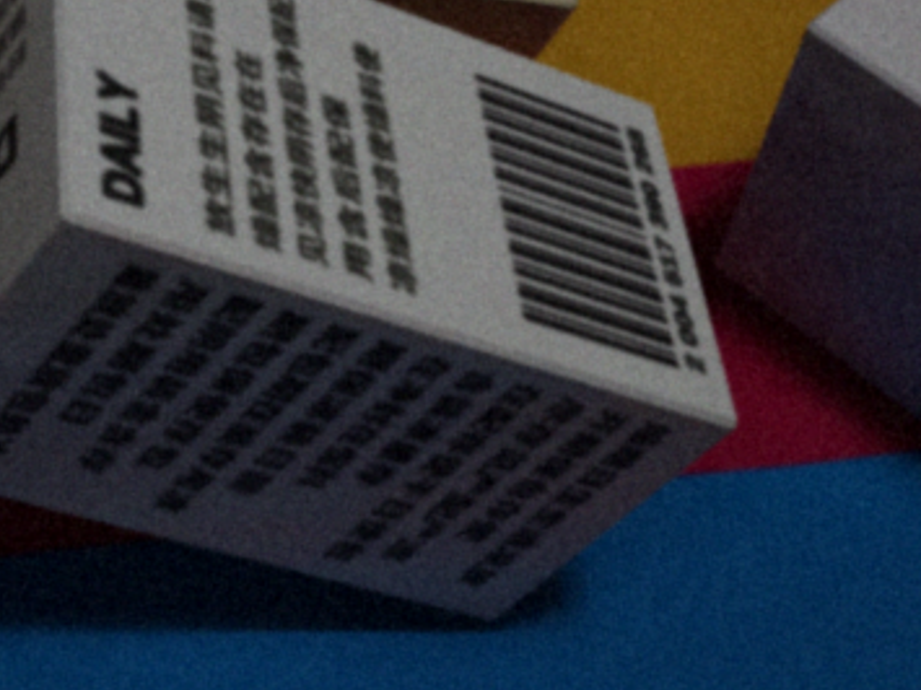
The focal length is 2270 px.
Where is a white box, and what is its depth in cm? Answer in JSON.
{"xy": [450, 302], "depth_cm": 19.6}
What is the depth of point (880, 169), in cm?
23.7
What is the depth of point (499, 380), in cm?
19.9
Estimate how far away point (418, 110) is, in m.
0.211
